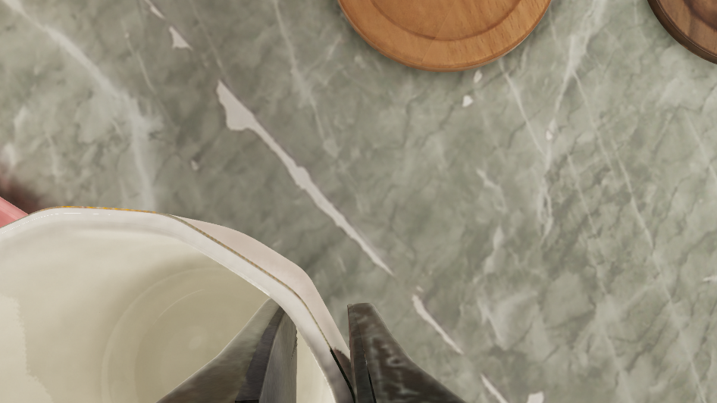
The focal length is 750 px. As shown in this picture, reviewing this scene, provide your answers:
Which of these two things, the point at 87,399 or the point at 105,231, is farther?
the point at 87,399

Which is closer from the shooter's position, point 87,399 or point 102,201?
point 87,399

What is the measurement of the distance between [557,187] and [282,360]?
20.2 cm

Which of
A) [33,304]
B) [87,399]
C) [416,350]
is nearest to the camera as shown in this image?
[33,304]

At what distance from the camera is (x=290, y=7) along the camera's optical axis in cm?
30.3

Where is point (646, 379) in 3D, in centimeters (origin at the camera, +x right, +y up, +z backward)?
(11.4, -7.1, -29.5)

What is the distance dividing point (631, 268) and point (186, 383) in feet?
0.78

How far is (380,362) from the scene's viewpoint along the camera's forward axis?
108 millimetres

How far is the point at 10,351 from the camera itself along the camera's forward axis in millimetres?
164

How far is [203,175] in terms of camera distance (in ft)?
0.98

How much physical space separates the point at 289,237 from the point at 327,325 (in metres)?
0.16

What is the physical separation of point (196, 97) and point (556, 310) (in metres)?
0.17

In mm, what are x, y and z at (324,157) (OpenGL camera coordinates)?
(-14, 17, -299)

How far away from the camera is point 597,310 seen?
296 mm

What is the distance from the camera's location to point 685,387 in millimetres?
295

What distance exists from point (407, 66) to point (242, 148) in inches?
2.89

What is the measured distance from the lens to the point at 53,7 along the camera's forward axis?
30.1 cm

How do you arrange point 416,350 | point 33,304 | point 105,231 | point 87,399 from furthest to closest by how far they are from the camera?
point 416,350, point 87,399, point 33,304, point 105,231

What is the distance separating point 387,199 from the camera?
29.8cm

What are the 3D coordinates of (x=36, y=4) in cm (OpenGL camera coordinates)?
(-12.8, 7.8, -30.1)

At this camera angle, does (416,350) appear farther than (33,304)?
Yes

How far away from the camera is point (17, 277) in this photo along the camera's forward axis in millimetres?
143

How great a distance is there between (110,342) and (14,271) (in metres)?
0.08
